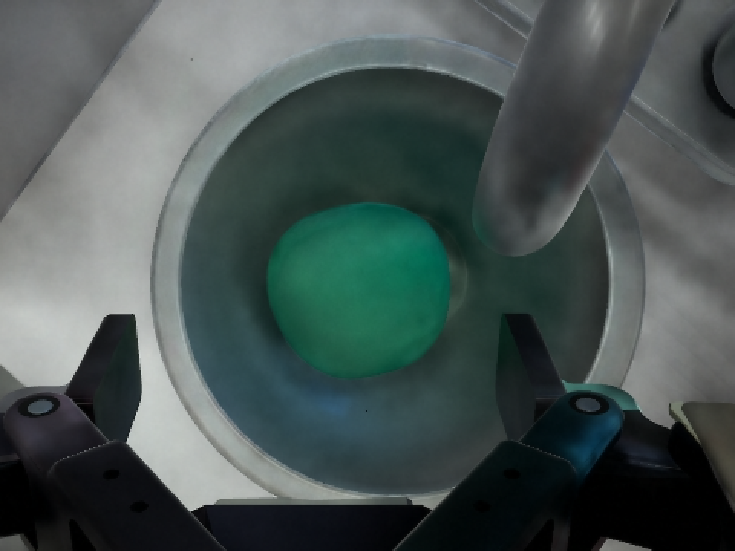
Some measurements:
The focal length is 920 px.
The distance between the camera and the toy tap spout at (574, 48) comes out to 14.3 centimetres.
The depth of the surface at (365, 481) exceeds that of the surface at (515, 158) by 16.5 centimetres.
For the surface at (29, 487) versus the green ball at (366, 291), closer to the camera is the surface at (29, 487).
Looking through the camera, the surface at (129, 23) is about 31.2 centimetres away.
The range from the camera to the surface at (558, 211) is 16.8 centimetres.
